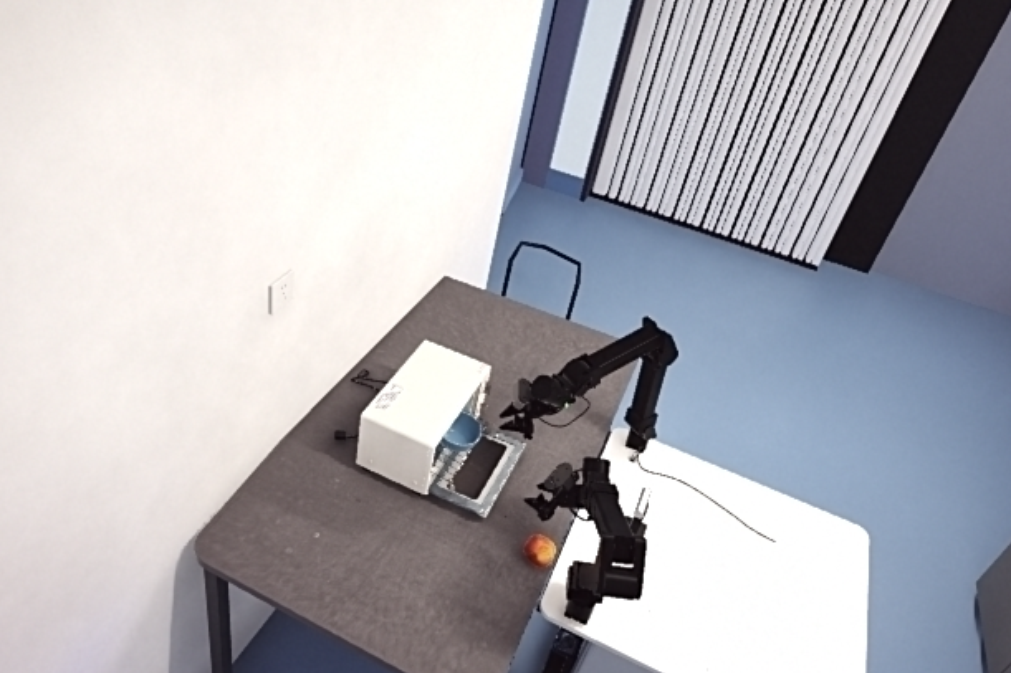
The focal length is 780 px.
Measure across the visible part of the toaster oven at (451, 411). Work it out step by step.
True size ≈ 39.5 cm
Edge pixels: (414, 492), (475, 360)
Size in pixels = √((475 - 414)² + (492 - 360)²) = 145 px
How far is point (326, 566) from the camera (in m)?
1.79
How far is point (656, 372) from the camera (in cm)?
201.8
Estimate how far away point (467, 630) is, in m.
1.71
